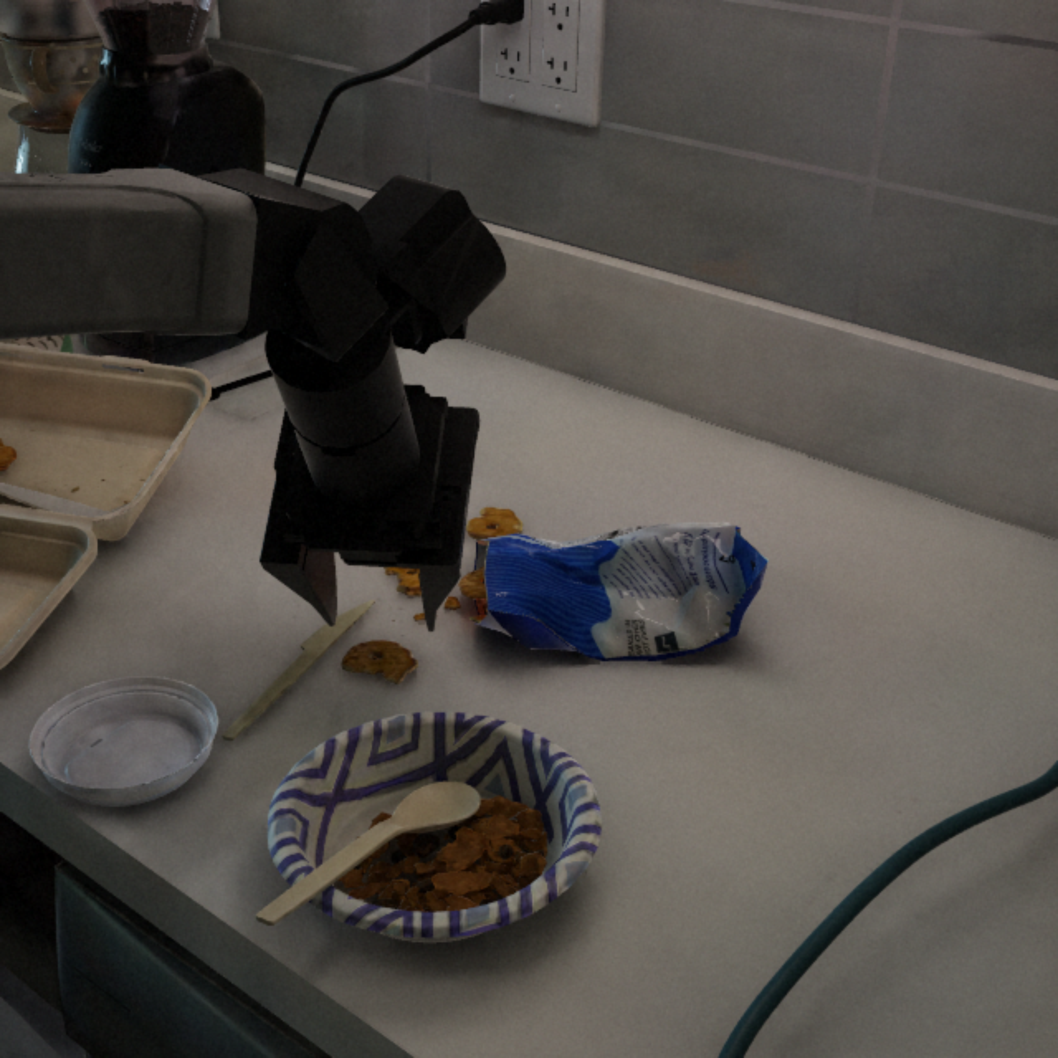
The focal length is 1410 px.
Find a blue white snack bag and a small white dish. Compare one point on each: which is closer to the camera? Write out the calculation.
Blue white snack bag: at (695, 584), depth ≈ 82.6 cm
Small white dish: at (124, 744), depth ≈ 73.8 cm
Compare the depths: 73.8 < 82.6
Closer to the camera: small white dish
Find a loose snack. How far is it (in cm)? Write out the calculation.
Pixel: (392, 670)
Edges: (349, 650), (416, 668)
Apparent size = √((416 − 349)² + (668 − 650)²) = 69 px
Actual size ≈ 4.1 cm
Depth = focal length × actual size / apparent size = 1410 × 4.1 / 69 = 83.8 cm
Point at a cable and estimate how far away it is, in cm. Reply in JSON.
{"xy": [799, 961], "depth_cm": 56.7}
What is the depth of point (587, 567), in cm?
82.3
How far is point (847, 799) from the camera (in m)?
0.718
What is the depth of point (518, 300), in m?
1.179
